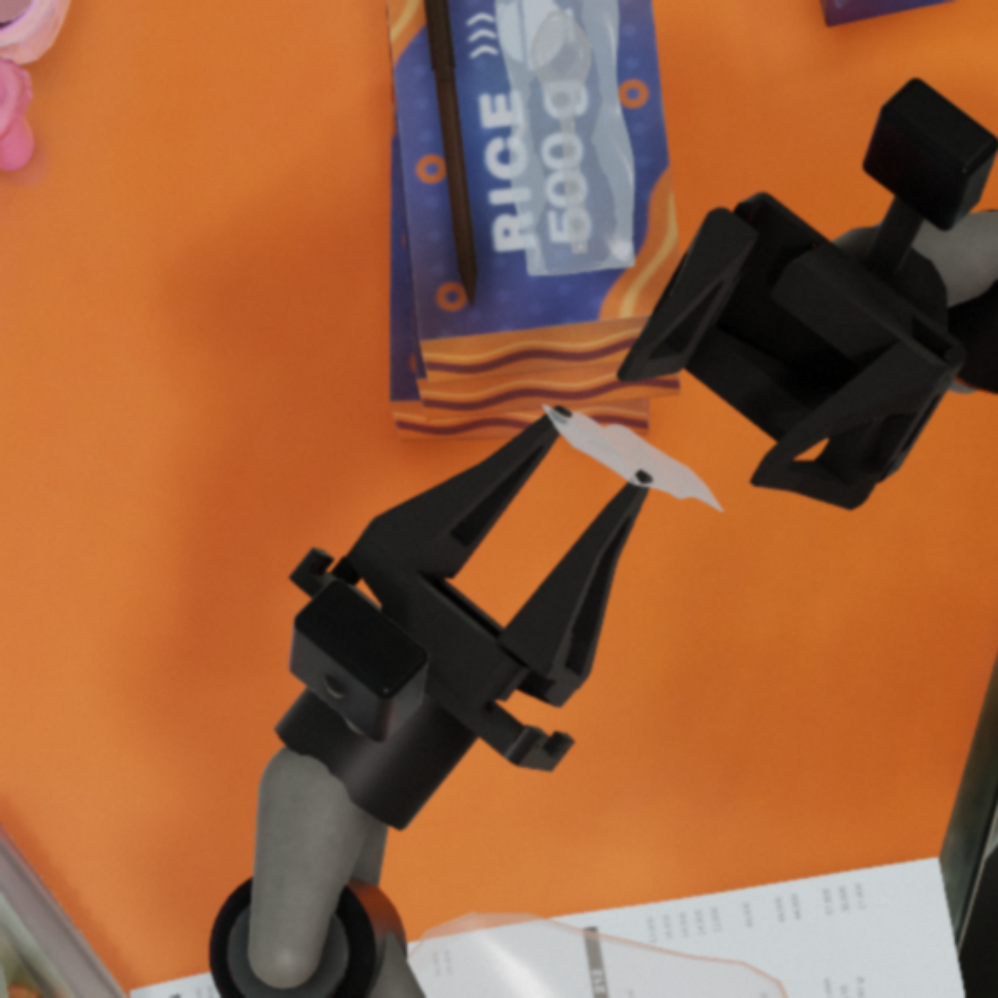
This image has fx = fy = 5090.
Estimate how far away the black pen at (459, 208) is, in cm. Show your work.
True size ≈ 9.4 cm
Opposite edges: (445, 81), (471, 306)
Size in pixels = sqrt((471 - 445)^2 + (306 - 81)^2) = 226 px
Depth = focal length * true size / size in pixels = 5090 * 9.4 / 226 = 211.7 cm
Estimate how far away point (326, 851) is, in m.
1.697
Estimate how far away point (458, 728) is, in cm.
171.1
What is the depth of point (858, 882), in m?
2.094
